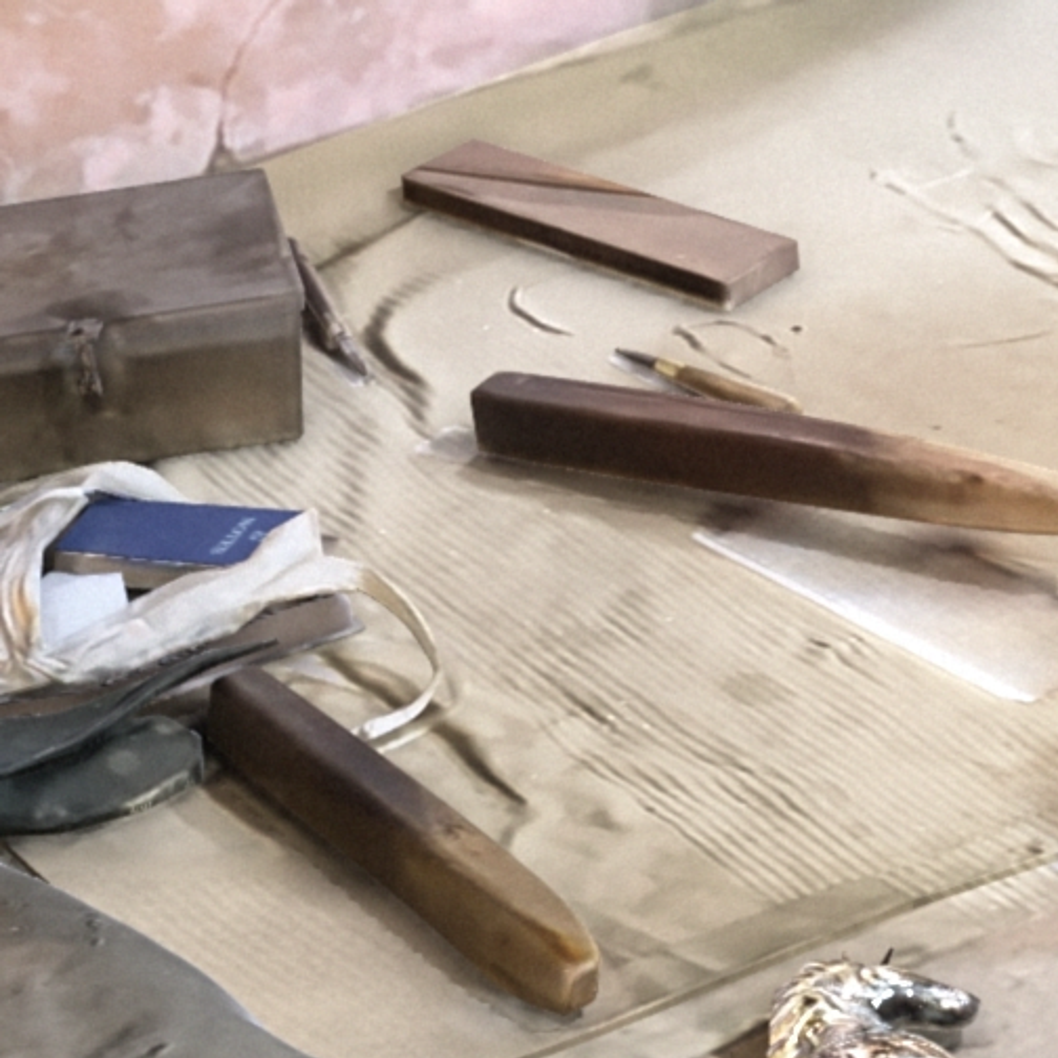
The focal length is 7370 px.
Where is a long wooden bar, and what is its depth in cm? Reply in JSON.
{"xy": [464, 870], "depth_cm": 287.7}
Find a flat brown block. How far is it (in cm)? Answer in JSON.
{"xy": [607, 227], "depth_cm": 338.5}
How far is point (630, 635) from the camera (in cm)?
309.1
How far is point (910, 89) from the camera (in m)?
3.54
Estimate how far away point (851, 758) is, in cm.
299.6
